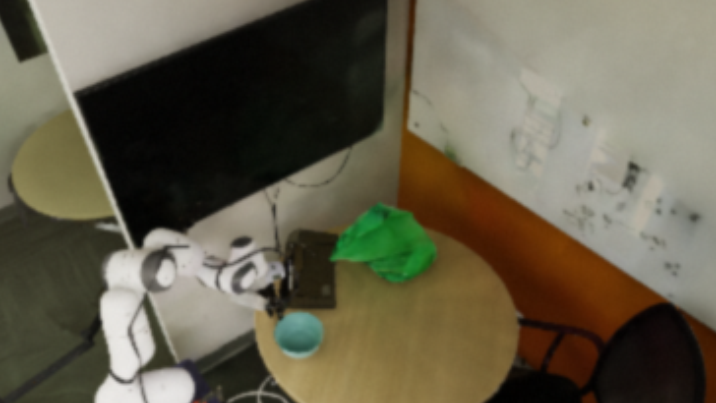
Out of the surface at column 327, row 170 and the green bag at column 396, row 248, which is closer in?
green bag at column 396, row 248

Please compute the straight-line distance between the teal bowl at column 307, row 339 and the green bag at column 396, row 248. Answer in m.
0.46

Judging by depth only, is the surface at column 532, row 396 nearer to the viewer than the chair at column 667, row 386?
Nope.

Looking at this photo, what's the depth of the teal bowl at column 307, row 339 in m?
2.02

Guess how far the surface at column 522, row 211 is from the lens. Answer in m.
2.32

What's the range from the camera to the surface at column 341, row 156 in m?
2.54

